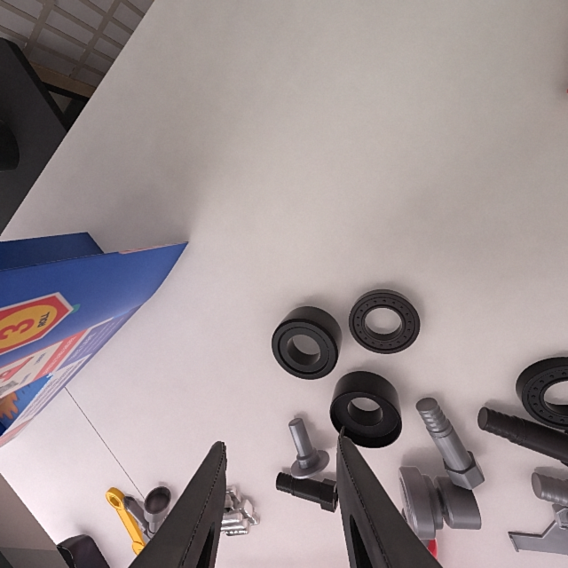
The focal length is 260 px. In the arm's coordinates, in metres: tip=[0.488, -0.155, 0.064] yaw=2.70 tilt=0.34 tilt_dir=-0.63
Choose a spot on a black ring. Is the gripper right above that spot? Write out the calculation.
Black ring: pixel (401, 334)
Where the gripper would land: (324, 341)
Offset right in the image ≈ 0.044 m
Offset up in the image ≈ 0.007 m
Image right, in the arm's axes = (cos(yaw), sin(yaw)) = (cos(2.70), sin(2.70)) = (-0.904, 0.427)
Image up, in the arm's axes = (-sin(yaw), cos(yaw)) = (-0.427, -0.904)
Move = offset right * image right + offset up * image up = 0.044 * (-0.904, 0.427) + 0.007 * (-0.427, -0.904) = (-0.043, 0.012) m
Target = tip + move = (0.488, -0.155) + (-0.043, 0.012) = (0.445, -0.143) m
Length of the move = sqrt((-0.043)^2 + 0.012^2) = 0.045 m
Lined up (within 0.02 m)? 0.045 >= 0.02, so no
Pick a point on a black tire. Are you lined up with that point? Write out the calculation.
Black tire: pixel (381, 391)
Where the gripper would land: (324, 341)
Offset right in the image ≈ 0.036 m
Offset up in the image ≈ -0.030 m
Image right, in the arm's axes = (cos(yaw), sin(yaw)) = (cos(2.70), sin(2.70)) = (-0.904, 0.427)
Image up, in the arm's axes = (-sin(yaw), cos(yaw)) = (-0.427, -0.904)
Move = offset right * image right + offset up * image up = 0.036 * (-0.904, 0.427) + (-0.030) * (-0.427, -0.904) = (-0.020, 0.042) m
Target = tip + move = (0.488, -0.155) + (-0.020, 0.042) = (0.468, -0.113) m
Length of the move = sqrt((-0.020)^2 + 0.042^2) = 0.047 m
Lined up (within 0.02 m)? 0.047 >= 0.02, so no
